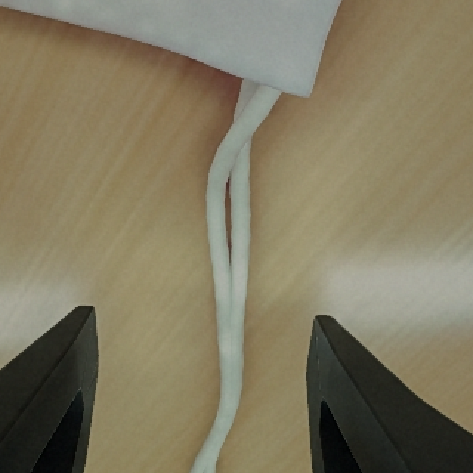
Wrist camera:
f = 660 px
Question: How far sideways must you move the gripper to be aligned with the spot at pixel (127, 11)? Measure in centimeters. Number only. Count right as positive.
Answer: -1.1

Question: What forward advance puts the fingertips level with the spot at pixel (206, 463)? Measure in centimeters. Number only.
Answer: 1.4

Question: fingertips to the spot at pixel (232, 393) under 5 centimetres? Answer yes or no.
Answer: yes

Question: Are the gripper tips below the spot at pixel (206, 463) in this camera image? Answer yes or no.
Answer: no

